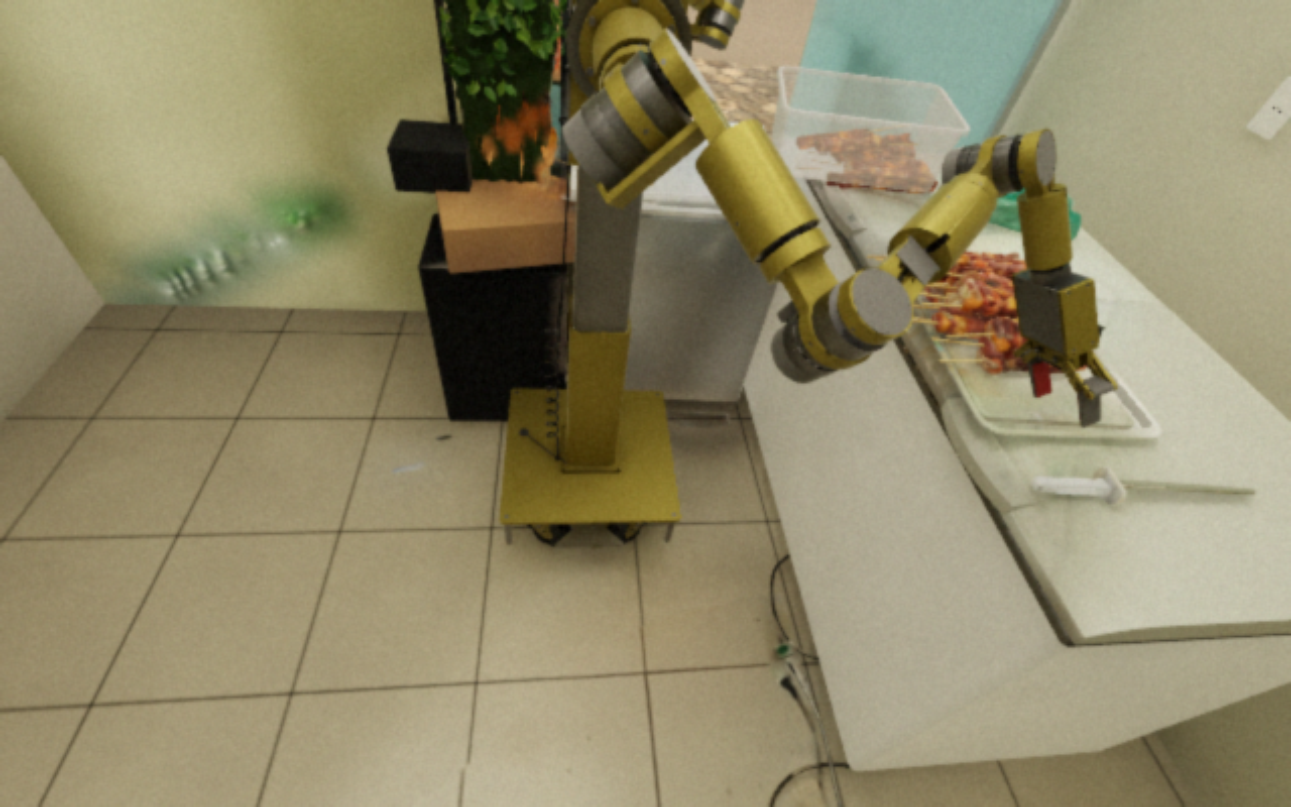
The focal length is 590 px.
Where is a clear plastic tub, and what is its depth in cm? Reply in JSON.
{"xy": [854, 107], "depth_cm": 168.8}
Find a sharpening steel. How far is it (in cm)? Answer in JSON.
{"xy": [1110, 489], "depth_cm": 91.2}
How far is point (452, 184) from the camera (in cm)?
158.0
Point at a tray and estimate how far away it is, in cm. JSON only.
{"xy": [1144, 422], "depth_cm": 104.1}
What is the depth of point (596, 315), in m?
1.327
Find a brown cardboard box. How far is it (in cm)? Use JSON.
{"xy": [511, 208], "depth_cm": 156.9}
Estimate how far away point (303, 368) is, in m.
2.273
